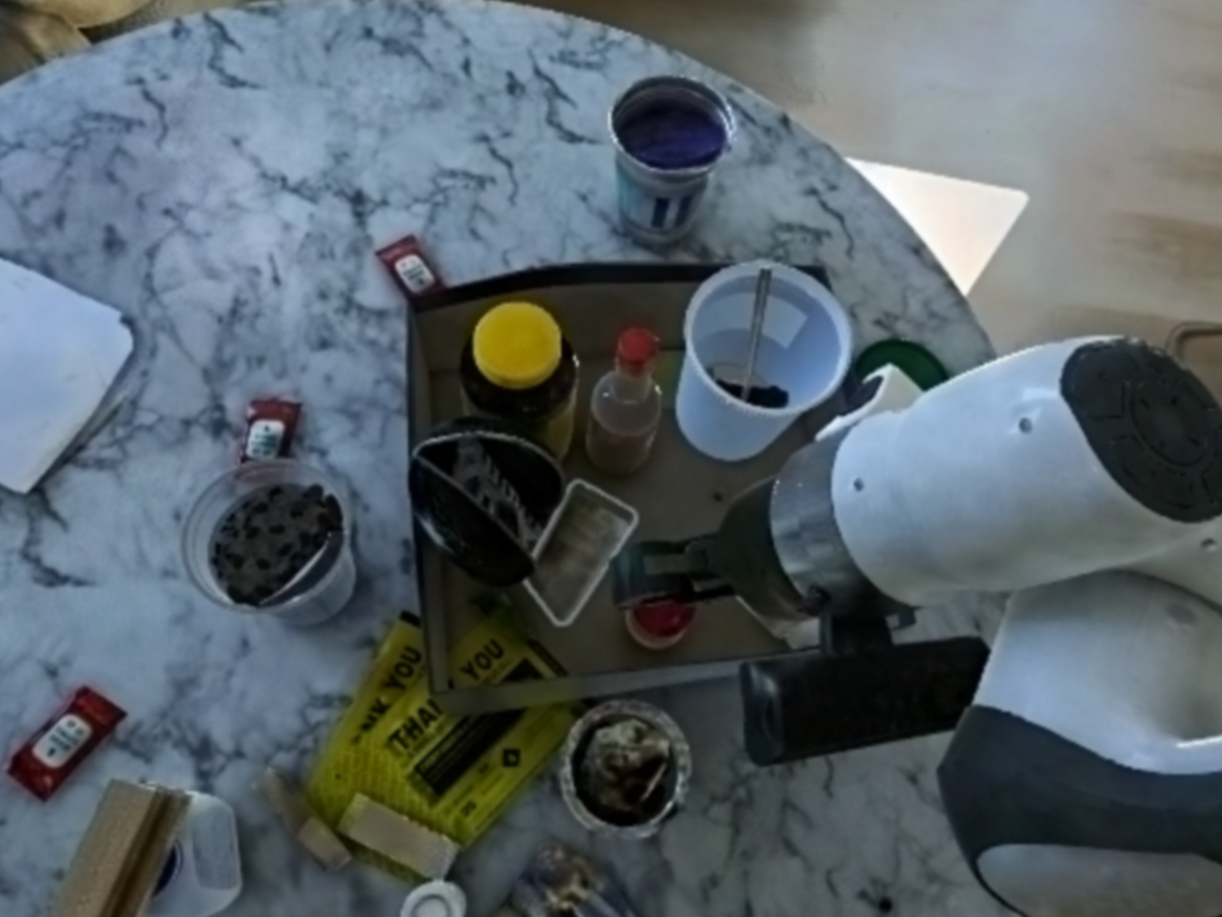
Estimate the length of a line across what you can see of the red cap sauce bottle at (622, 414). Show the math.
Actual span ≈ 4.8 cm
Edges: (591, 410), (658, 419)
Apparent span = √((658 - 591)² + (419 - 410)²) = 68 px
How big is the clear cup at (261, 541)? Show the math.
Actual span ≈ 9.8 cm
Edges: (180, 541), (349, 541)
Apparent span = 349 - 180 = 169 px
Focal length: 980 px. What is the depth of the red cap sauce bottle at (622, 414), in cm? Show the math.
Distance from the camera = focal length · actual span / apparent span = 980 · 4.8 / 68 = 69.2 cm
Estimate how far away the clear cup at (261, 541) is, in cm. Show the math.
Distance from the camera = focal length · actual span / apparent span = 980 · 9.8 / 169 = 56.8 cm
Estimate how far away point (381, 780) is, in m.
0.658
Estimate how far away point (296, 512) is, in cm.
63.1
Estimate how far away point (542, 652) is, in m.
0.703
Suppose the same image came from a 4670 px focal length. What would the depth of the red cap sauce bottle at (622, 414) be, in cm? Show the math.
Distance from the camera = focal length · actual span / apparent span = 4670 · 4.8 / 68 = 329.6 cm
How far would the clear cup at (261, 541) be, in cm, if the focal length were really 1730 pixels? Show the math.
Distance from the camera = focal length · actual span / apparent span = 1730 · 9.8 / 169 = 100.3 cm
